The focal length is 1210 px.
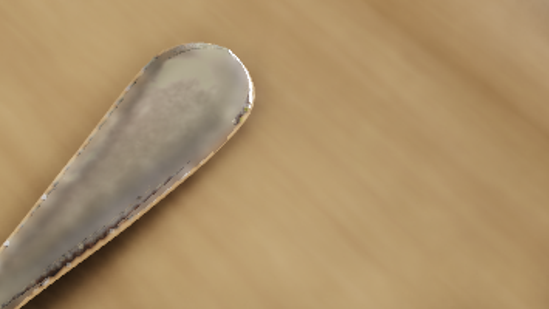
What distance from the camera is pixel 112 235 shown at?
221mm

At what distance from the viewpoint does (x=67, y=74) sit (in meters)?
0.247

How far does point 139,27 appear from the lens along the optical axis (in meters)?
0.254

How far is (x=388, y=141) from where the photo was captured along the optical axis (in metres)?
0.237

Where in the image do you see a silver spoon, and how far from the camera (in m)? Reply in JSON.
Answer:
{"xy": [170, 130], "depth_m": 0.235}

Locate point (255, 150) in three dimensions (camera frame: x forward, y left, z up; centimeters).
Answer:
(23.7, 0.4, 0.1)

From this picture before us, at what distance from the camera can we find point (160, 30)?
0.253 m

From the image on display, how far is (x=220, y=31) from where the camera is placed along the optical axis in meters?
0.253

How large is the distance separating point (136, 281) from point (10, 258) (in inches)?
0.92

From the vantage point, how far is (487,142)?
23.7cm

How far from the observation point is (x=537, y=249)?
224 millimetres

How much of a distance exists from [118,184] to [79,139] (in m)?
0.017

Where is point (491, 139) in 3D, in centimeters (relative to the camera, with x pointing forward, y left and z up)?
(23.7, -4.3, 0.3)
